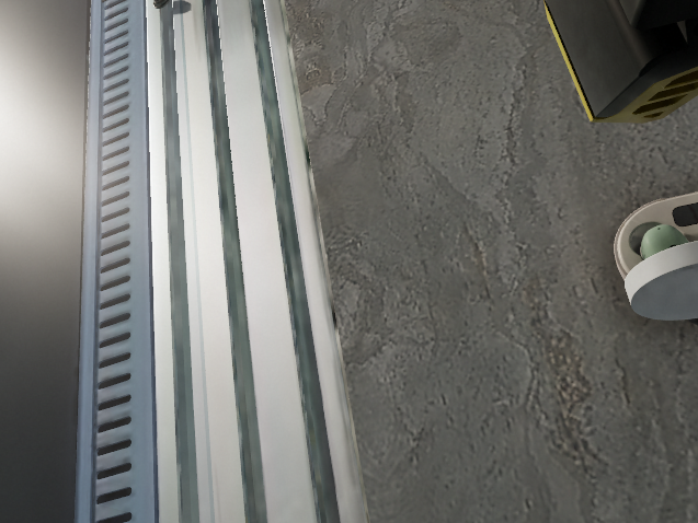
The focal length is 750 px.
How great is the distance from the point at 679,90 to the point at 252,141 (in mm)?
260

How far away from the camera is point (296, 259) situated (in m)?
0.359

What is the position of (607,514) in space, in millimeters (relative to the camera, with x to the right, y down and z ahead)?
(86, 84, 249)

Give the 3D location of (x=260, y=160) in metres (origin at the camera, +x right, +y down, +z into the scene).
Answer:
(-0.045, -0.051, 0.385)

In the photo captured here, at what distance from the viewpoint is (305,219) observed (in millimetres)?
357

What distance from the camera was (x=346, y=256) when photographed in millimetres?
336

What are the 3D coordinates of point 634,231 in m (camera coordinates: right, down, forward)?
(0.104, -0.011, 0.275)

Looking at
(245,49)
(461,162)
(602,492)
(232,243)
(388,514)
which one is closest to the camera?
(602,492)

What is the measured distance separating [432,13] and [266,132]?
0.104m

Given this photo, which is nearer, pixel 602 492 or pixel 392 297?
pixel 602 492

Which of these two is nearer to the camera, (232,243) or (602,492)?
(602,492)

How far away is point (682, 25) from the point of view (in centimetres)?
13.1

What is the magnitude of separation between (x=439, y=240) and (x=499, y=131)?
58 mm

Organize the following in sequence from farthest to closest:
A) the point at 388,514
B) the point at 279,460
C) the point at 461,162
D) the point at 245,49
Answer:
the point at 245,49, the point at 461,162, the point at 279,460, the point at 388,514

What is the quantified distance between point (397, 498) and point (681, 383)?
108mm

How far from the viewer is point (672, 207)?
27.3cm

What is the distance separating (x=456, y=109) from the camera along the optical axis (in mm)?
354

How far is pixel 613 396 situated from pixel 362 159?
16.0 centimetres

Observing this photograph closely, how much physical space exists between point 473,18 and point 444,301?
0.155 meters

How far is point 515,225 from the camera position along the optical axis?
31.4cm

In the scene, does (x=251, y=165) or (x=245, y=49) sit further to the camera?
(x=245, y=49)

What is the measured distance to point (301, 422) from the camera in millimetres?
306

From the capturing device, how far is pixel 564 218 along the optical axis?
307 mm
